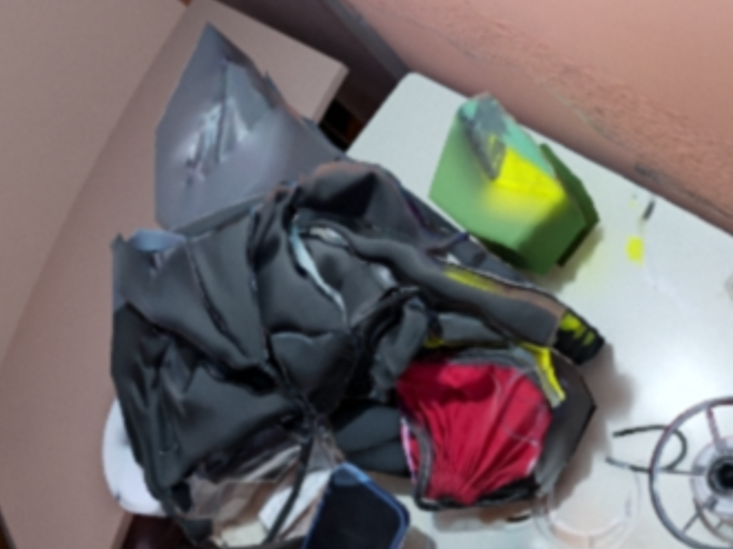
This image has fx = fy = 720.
Q1. Depth order question: does pixel (171, 160) come after the red drawstring bag at (512, 448) going away from the camera?
A1. Yes.

Q2. What is the distance between the camera and pixel (253, 342)? [inches] Just the number.
A2. 20.8

Q3. How far does pixel (594, 342) lie from the point of view of this shot? [inches] Just the number.
A3. 21.0

Q4. How far back from the lens is pixel (397, 368)? [inches] Just the number.
A4. 19.9

Q5. Please tell me the depth of pixel (240, 125) as seen from the camera. [inches] Just the number.
A5. 27.4

Q6. how far is the red drawstring bag at (512, 448) from pixel (171, 160) in real life
[inches] Just the number.
A6. 18.7

